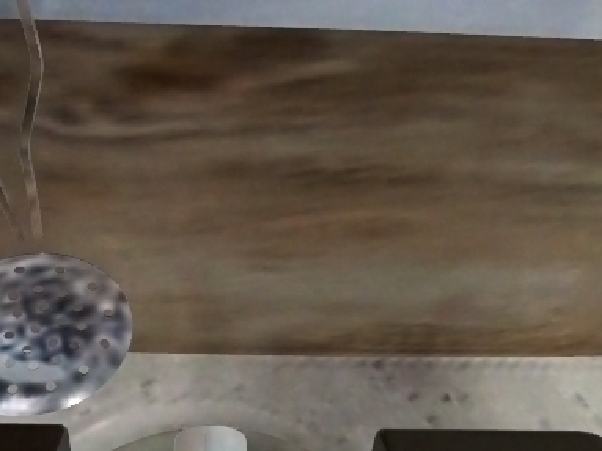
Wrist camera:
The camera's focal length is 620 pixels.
1. Could you estimate how far the silver slotted ladle at column 25, row 403 is from the camera?
16.4 centimeters.
2. Guess how far the spot at column 22, row 365 is from the lens.
16.2 centimeters.
3. Can you measure the spot at column 549, row 412 to the silver slotted ladle at column 25, row 403?
18.3 centimeters.
4. How far into the scene is the spot at column 549, row 412, counting from the camera?
24.3 centimeters.
5. What distance is the spot at column 576, row 403 from the camera at?
24.7 centimeters.
6. What distance separates the spot at column 470, row 363 from the spot at column 461, row 395?
1.6 centimeters.
7. Taking 40 centimeters as the threshold, is the spot at column 470, row 363 beyond it from the camera? Reply YES or NO.
NO.
